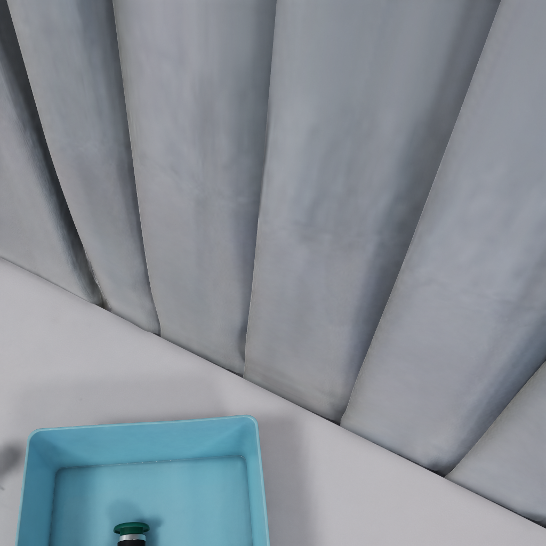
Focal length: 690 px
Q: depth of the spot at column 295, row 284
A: 64.7 centimetres.
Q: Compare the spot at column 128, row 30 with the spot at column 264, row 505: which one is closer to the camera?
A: The spot at column 128, row 30.
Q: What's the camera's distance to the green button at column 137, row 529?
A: 72.9 centimetres.
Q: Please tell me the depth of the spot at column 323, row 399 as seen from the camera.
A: 82.1 centimetres.
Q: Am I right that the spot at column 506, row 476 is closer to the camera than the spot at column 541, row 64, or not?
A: No.
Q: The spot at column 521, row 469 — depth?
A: 70.2 centimetres.
